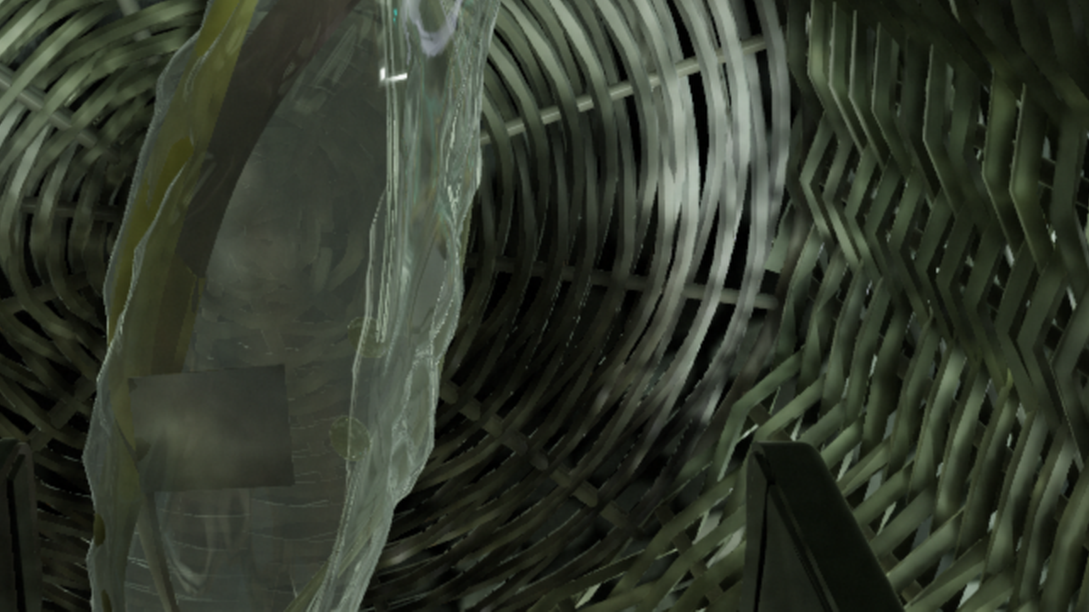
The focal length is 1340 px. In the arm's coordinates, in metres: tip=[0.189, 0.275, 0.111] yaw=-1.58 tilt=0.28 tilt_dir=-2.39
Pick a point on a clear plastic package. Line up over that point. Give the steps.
Clear plastic package: pixel (229, 338)
Going straight down, the gripper lands at: (358, 363)
Offset right in the image ≈ -0.015 m
Offset up in the image ≈ -0.001 m
Image right, in the arm's axes = (cos(yaw), sin(yaw)) = (cos(-1.58), sin(-1.58)) = (-0.009, -1.000)
Image up, in the arm's axes = (-sin(yaw), cos(yaw)) = (1.000, -0.009)
Move = offset right · image right + offset up · image up = -0.015 · (-0.009, -1.000) + (-0.001) · (1.000, -0.009) = (-0.001, 0.015) m
New position = tip + move = (0.189, 0.275) + (-0.001, 0.015) = (0.188, 0.290) m
Length of the move = √((-0.001)² + 0.015²) = 0.015 m
Already lined up (within 0.02 m)? 0.015 < 0.02, so yes
